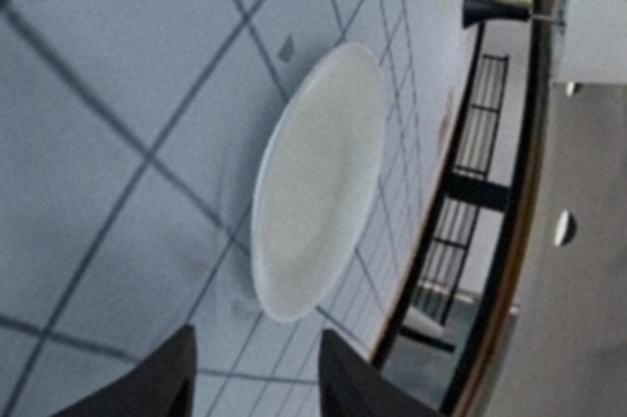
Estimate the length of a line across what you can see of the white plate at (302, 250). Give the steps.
Physical span ≈ 14.8 cm
Edges: (282, 321), (352, 42)
Span in the image = √((352 - 282)² + (321 - 42)²) = 288 px
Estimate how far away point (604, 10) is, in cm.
47.4
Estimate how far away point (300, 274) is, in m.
0.237
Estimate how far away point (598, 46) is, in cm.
49.7
